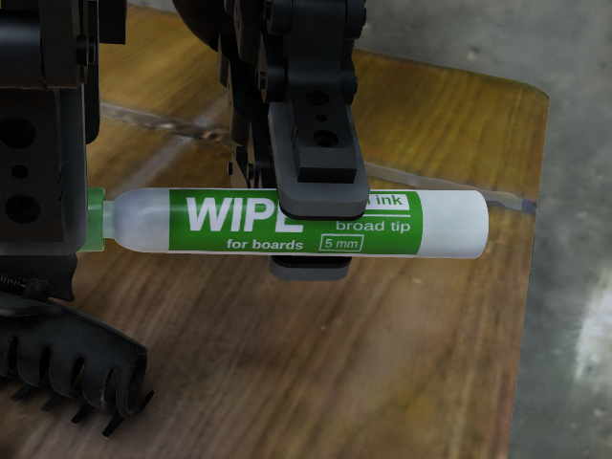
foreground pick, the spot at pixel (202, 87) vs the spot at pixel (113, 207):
the spot at pixel (113, 207)
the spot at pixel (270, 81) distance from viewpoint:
0.222 metres
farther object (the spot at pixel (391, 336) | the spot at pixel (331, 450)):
the spot at pixel (391, 336)
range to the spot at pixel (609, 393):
0.803 metres
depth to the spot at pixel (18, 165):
0.158 metres
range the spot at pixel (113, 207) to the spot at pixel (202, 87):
0.414 metres
